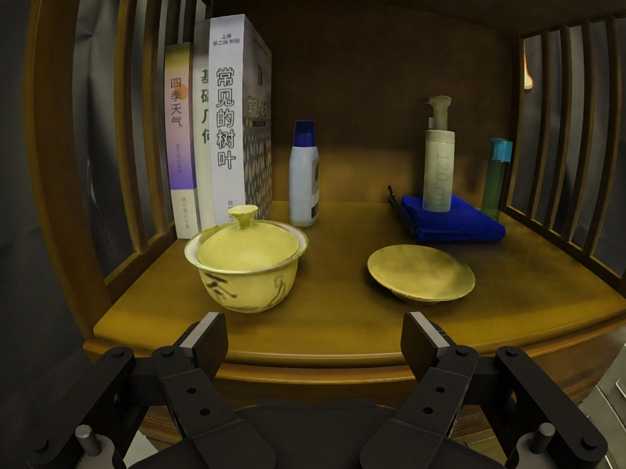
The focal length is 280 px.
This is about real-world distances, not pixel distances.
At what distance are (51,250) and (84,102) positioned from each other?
0.775 m

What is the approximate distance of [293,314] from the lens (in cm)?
20.4

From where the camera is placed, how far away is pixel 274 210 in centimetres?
43.5

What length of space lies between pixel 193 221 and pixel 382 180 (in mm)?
313

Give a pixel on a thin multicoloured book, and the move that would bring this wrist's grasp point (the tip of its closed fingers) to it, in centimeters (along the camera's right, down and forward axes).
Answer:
(175, 95), offset (-15.3, -20.0, 12.7)

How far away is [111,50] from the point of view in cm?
60.4

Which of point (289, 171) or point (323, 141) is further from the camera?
point (323, 141)

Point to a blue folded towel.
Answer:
(448, 228)

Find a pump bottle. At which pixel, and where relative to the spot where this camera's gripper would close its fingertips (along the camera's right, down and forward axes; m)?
(434, 157), offset (0.180, -0.161, 0.247)

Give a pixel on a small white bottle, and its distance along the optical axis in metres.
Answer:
(309, 212), 0.358 metres

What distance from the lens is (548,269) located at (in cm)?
25.4

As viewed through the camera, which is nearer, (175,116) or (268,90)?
(175,116)

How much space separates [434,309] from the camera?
206mm

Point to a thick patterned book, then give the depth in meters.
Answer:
(247, 121), 0.262 meters

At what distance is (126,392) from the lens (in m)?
0.072

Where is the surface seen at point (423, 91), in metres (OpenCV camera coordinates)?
(0.185, -0.240, 0.406)

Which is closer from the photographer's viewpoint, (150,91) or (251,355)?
(251,355)

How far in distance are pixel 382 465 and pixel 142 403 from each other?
8.4 cm

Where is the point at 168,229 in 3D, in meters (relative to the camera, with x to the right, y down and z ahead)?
(-0.171, -0.006, 0.303)

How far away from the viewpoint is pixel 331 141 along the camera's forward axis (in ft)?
1.459

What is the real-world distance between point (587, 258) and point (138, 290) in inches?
20.94

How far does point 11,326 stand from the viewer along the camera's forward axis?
0.373m

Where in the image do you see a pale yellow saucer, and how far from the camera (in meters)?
(441, 281), 0.227 meters
